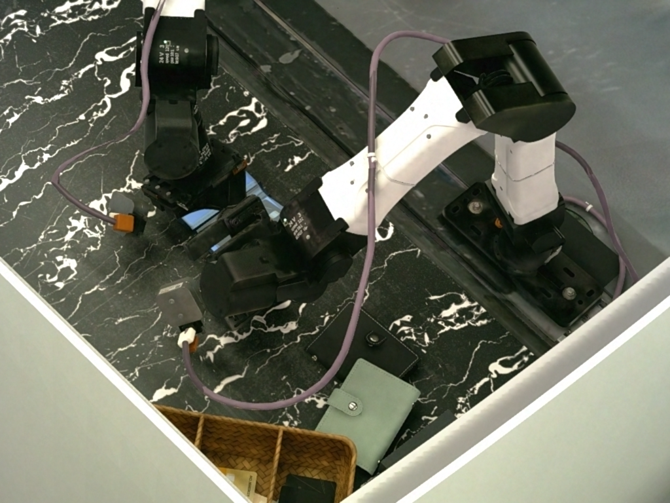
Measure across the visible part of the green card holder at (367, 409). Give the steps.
True size ~ 8.3 cm
Opposite edges: (331, 394), (397, 433)
Size in the image = sqrt((397 - 331)**2 + (433 - 394)**2) = 77 px
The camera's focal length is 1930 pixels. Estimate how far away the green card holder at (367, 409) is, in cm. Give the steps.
Distance = focal length * true size / size in the image = 1930 * 8.3 / 77 = 208.0 cm
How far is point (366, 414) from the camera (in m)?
2.079
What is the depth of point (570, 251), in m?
2.247
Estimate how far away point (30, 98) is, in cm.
227.5
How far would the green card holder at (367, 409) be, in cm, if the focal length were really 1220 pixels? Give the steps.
Distance = focal length * true size / size in the image = 1220 * 8.3 / 77 = 131.5 cm
